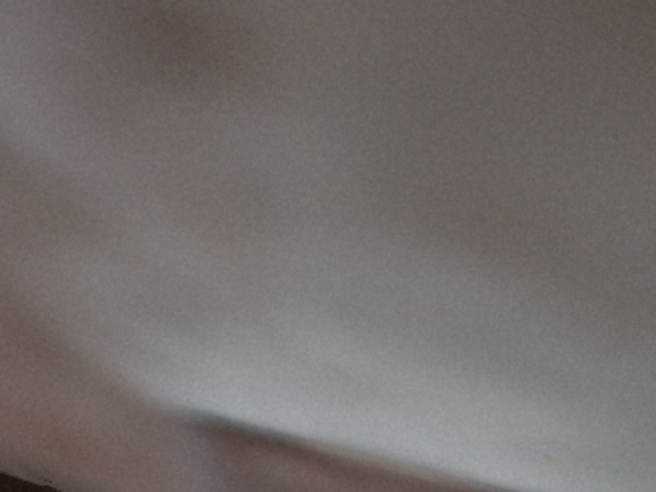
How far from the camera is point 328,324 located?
1.953 meters

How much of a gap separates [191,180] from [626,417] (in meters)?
0.865

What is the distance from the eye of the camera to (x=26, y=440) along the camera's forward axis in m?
3.128

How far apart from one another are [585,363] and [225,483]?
4.223 ft

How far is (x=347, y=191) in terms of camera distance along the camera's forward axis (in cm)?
164.6

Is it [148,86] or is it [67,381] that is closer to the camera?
[148,86]

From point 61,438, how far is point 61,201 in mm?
1221

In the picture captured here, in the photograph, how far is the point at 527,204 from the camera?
1514mm

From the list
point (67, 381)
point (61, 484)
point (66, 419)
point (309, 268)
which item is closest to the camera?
point (309, 268)

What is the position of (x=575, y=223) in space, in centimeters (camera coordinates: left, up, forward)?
(-36.1, 3.6, 150.7)

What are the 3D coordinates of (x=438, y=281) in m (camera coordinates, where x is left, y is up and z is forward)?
(-0.185, -0.057, 1.726)

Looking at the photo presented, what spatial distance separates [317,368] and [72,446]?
1.241m

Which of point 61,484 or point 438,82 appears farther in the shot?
point 61,484

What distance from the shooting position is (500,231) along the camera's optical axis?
157.9 cm

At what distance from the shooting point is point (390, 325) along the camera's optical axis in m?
1.876

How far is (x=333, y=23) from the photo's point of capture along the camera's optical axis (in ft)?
4.560

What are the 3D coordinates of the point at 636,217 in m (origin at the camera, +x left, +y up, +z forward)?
(-0.431, 0.044, 1.454)

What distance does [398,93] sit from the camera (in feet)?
4.736

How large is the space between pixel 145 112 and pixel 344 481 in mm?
1131

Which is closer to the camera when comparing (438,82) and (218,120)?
(438,82)

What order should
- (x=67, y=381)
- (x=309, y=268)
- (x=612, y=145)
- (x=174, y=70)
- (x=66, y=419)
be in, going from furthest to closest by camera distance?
1. (x=66, y=419)
2. (x=67, y=381)
3. (x=309, y=268)
4. (x=174, y=70)
5. (x=612, y=145)

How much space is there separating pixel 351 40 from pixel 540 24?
271 mm

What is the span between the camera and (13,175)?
2016 millimetres
